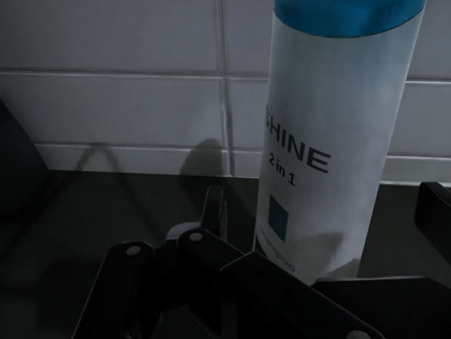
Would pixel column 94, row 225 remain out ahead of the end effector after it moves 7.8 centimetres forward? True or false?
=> True.
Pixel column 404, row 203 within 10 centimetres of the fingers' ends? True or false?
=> False.
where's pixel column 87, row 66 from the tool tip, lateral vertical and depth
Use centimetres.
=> Move 15.6 centimetres to the left, 4.3 centimetres up and 12.8 centimetres forward.
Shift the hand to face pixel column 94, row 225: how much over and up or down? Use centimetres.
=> Move 16.1 centimetres to the left and 8.7 centimetres down.
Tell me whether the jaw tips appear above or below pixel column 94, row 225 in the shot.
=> The jaw tips appear above pixel column 94, row 225 in the shot.
